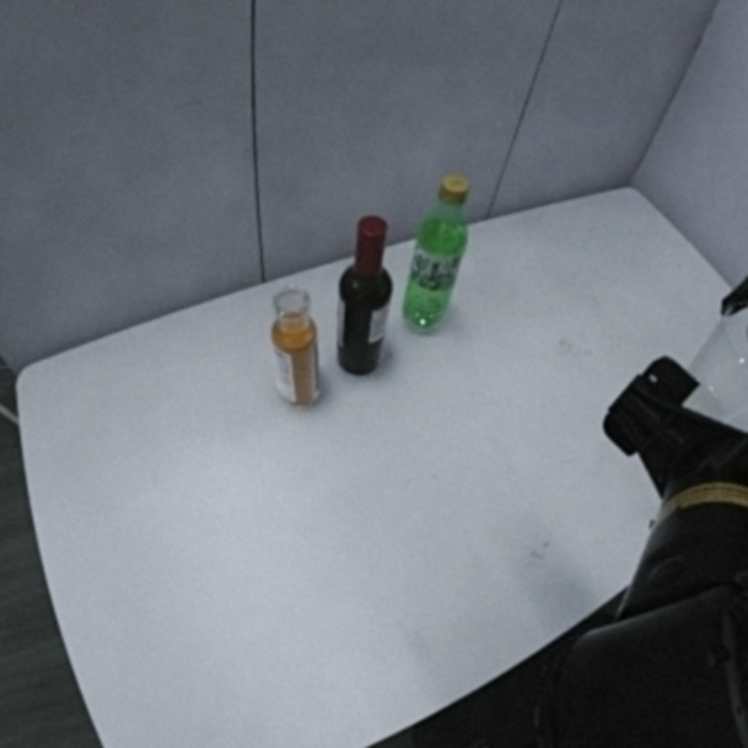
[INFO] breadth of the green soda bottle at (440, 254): 61 mm.
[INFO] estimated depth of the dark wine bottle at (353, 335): 597 mm.
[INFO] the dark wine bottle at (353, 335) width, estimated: 58 mm.
